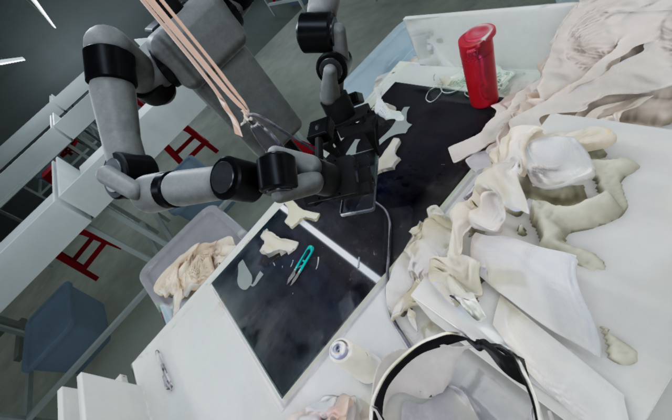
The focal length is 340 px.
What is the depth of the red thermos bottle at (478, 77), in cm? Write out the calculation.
Physical size: about 17.8 cm
Endpoints: (476, 25), (480, 109)
Size in the image = sqrt((480 - 476)^2 + (109 - 25)^2) = 84 px
Distance = focal length * physical size / size in the image = 340 * 17.8 / 84 = 72.0 cm
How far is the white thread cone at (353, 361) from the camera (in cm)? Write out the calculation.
Physical size: about 4.4 cm
Endpoints: (347, 372), (362, 347)
Size in the image = sqrt((362 - 347)^2 + (372 - 347)^2) = 29 px
Distance = focal length * physical size / size in the image = 340 * 4.4 / 29 = 51.6 cm
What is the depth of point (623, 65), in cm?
54.1
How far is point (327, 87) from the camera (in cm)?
60.5
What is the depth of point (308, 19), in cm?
55.6
